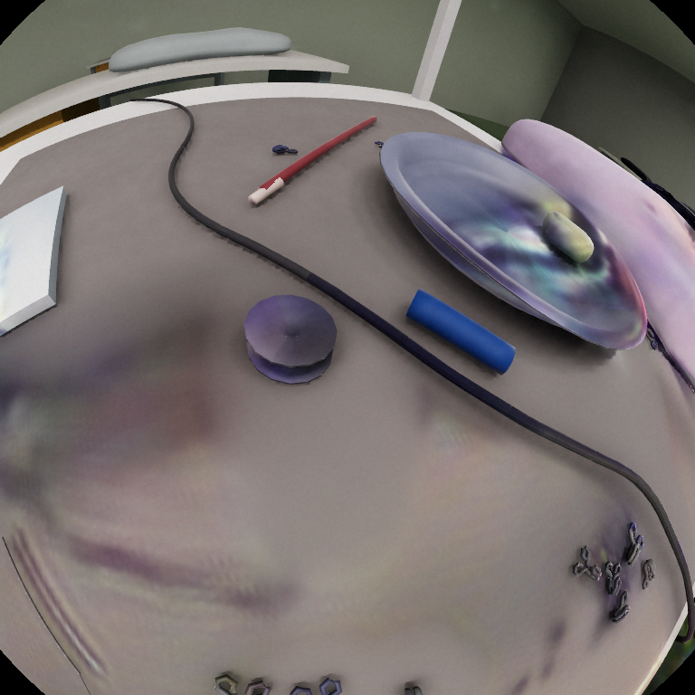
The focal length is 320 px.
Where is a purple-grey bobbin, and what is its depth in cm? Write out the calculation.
Pixel: (296, 335)
Edge pixels: (245, 330), (332, 348)
Apparent span = sqrt((332 - 245)^2 + (348 - 330)^2) = 89 px
True span ≈ 2.2 cm
Distance = focal length * true span / apparent span = 320 * 2.2 / 89 = 7.9 cm
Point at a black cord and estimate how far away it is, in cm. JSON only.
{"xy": [533, 426], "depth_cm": 7.8}
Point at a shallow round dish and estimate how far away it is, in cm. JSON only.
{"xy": [474, 201], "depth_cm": 16.0}
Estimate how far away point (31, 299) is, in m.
0.070
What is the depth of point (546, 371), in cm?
10.1
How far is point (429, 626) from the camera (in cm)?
5.2
